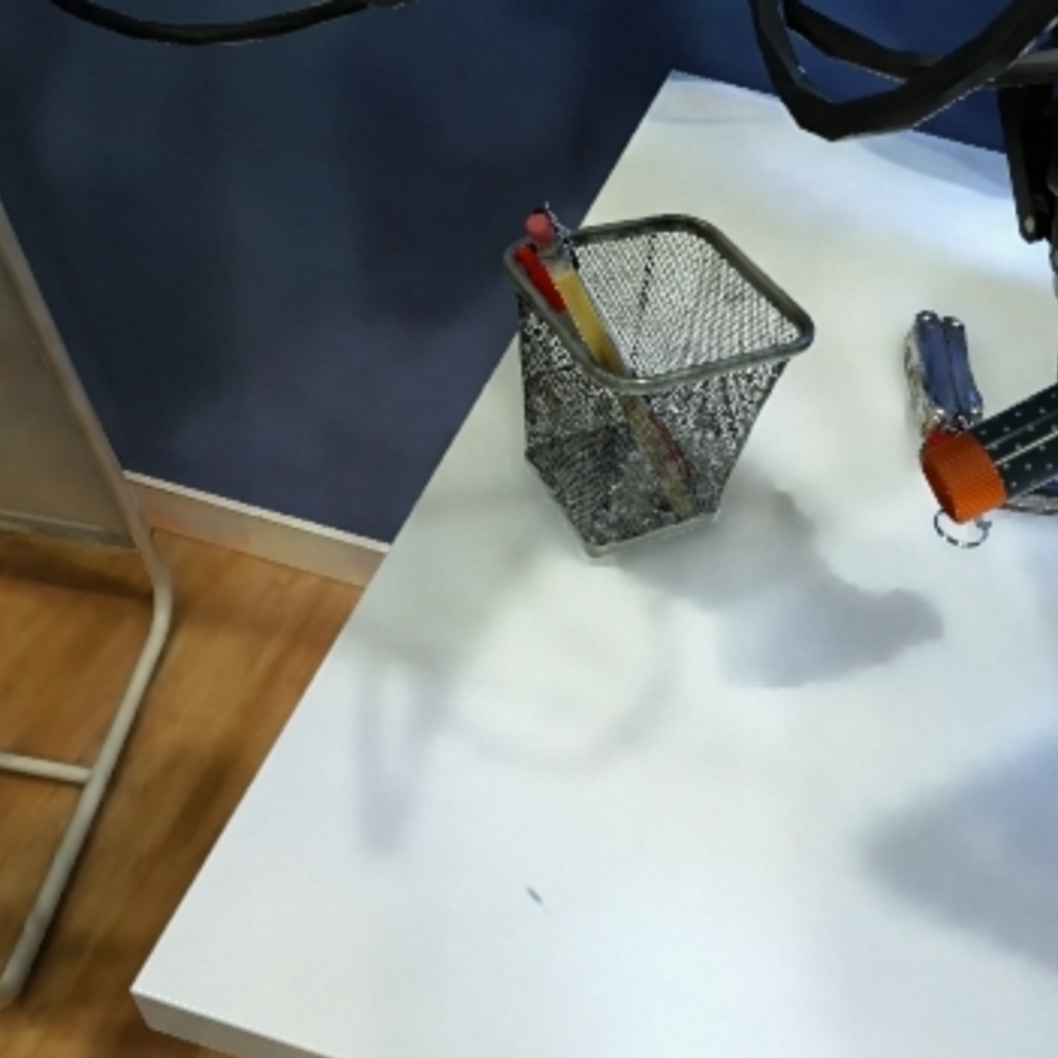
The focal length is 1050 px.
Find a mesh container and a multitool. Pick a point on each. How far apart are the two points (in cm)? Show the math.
Mesh container: pixel (601, 544), depth ≈ 44.8 cm
Multitool: pixel (926, 369), depth ≈ 55.6 cm
Difference across the image ≈ 19.4 cm
Depth difference = 55.6 − 44.8 = 10.8 cm
Total distance = √(difference across the image² + depth difference²) = √(19.4² + 10.8²) = 22.2 cm
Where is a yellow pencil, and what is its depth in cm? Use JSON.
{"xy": [550, 257], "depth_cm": 32.5}
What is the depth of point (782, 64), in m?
0.19
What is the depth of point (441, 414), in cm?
114.1
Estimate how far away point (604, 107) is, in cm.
86.4
